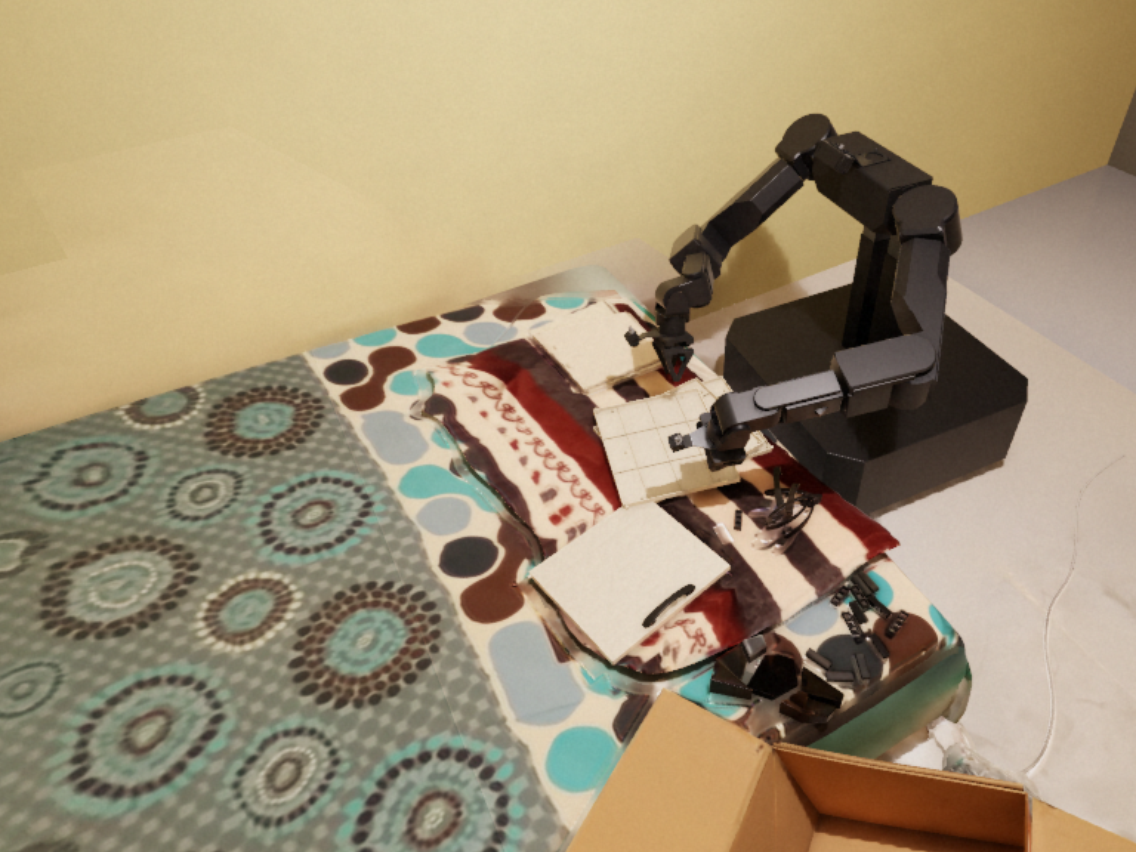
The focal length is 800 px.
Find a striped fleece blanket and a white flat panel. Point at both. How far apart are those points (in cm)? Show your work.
Striped fleece blanket: at (559, 490), depth ≈ 162.0 cm
White flat panel: at (608, 596), depth ≈ 141.0 cm
Gap in the image plane ≈ 18.0 cm
Depth gap = 162.0 − 141.0 = 21.0 cm
Straight-line distance = √(gap in the image plane² + depth gap²) = √(18.0² + 21.0²) = 27.7 cm
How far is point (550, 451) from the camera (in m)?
1.699
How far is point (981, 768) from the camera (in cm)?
144.6
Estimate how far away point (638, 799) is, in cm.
112.3
